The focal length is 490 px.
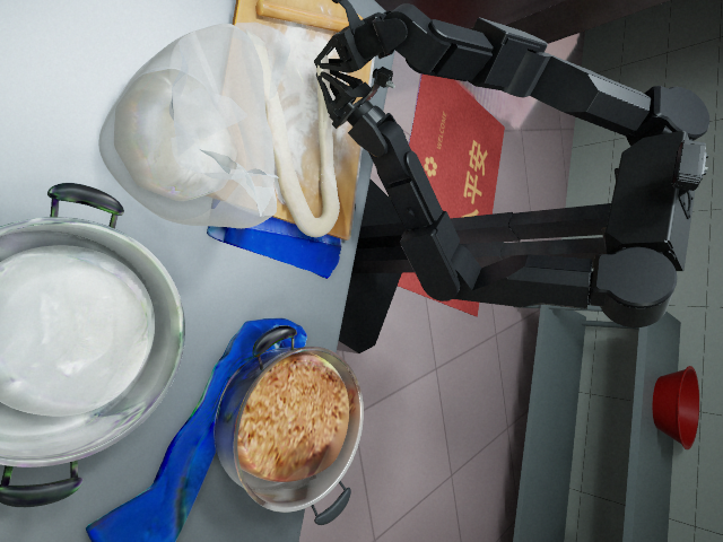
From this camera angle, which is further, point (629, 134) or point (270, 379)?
point (629, 134)

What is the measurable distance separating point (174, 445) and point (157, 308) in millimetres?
227

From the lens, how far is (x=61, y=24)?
704mm

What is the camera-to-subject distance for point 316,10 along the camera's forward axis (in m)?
1.005

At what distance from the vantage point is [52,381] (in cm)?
62.2

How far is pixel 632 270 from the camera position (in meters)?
0.892

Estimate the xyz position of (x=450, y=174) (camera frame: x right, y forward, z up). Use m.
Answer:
(0.476, 2.651, 0.518)

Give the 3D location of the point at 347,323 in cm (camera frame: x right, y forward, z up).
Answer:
(-5.1, 179.5, -19.1)

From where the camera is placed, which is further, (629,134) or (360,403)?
(629,134)

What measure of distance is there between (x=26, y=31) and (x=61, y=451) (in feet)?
1.850

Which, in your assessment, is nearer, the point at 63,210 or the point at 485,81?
the point at 63,210

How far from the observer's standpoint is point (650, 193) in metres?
0.953

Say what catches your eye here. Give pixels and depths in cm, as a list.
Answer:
- steel pot [292, 495]: 91.0 cm
- wooden rolling pin [306, 17]: 95.7 cm
- translucent plastic bag [202, 151]: 67.1 cm
- crumpled blue rag [166, 515]: 78.4 cm

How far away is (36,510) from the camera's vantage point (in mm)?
676

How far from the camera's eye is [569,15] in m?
2.356

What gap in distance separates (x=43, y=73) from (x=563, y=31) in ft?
7.890

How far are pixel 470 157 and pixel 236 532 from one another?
7.732ft

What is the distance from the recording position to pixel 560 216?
1223 millimetres
